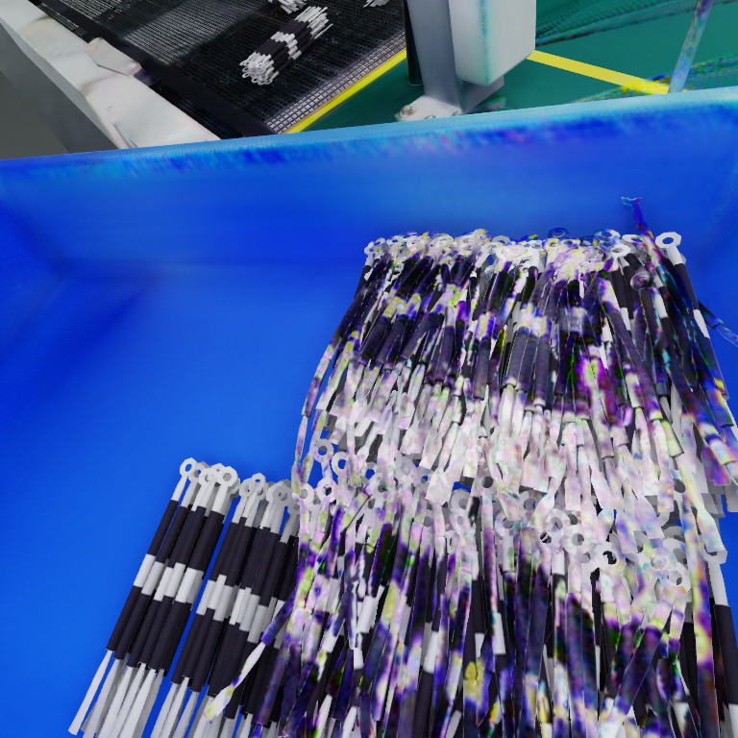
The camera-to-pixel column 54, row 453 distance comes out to 26 centimeters.
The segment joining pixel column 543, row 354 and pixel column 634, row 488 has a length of 5 centimeters.
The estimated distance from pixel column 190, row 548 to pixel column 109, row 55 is 62 centimeters.
